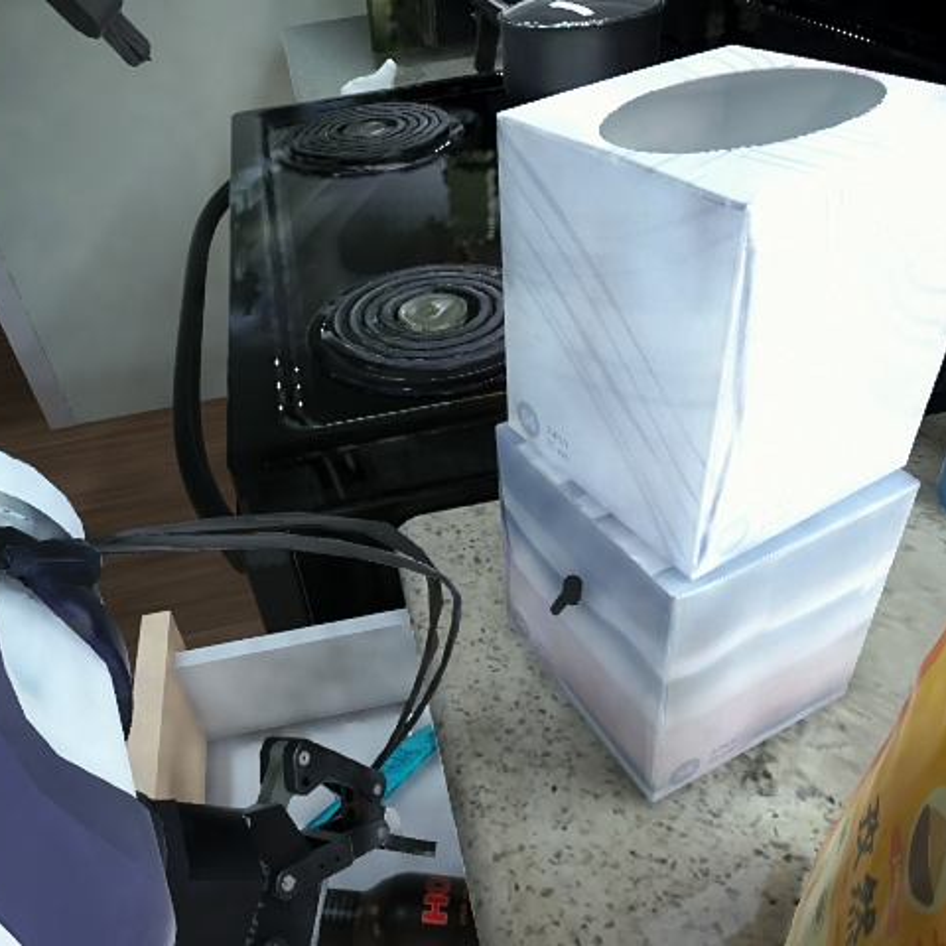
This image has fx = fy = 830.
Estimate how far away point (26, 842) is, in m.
0.128
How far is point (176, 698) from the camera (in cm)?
49.6
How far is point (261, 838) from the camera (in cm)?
34.4
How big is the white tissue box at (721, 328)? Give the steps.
Real span ~ 17.6 cm
Edges: (674, 565), (776, 53)
Span in pixels = sqrt((776 - 674)**2 + (565 - 53)**2) = 522 px
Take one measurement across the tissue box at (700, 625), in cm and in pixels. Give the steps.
Real span ~ 15.8 cm
Edges: (506, 603), (862, 645)
Span in pixels = sqrt((862 - 506)**2 + (645 - 603)**2) = 358 px
